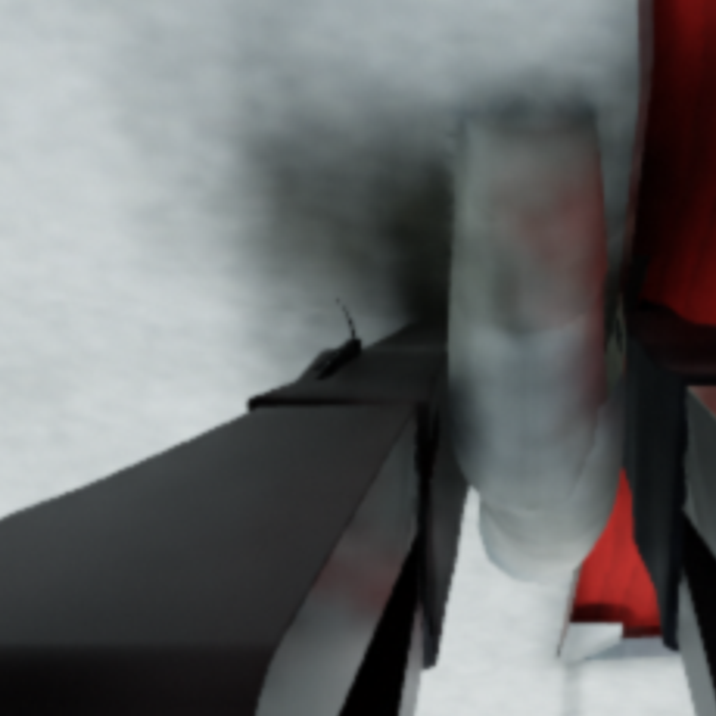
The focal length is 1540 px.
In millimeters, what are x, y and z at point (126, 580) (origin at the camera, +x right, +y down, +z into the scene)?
(-11, 11, 80)

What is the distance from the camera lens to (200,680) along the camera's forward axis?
2.74 inches

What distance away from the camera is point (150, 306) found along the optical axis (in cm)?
13.9

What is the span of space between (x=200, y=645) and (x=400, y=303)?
0.214 ft

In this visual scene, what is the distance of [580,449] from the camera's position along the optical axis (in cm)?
12.1

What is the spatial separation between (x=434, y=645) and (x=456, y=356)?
2.4 centimetres

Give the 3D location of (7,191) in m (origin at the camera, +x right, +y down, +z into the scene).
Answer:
(-0.028, -0.014, 0.127)

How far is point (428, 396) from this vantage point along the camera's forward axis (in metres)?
0.113

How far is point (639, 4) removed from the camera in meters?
0.104

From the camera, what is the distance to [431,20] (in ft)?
0.350

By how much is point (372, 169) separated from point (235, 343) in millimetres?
29

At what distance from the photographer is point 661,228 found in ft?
0.432

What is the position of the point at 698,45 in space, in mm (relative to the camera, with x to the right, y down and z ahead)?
(26, -24, 114)

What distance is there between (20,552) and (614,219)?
5.7cm

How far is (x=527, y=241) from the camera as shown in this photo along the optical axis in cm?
11.0

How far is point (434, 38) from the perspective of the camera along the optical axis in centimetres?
10.8
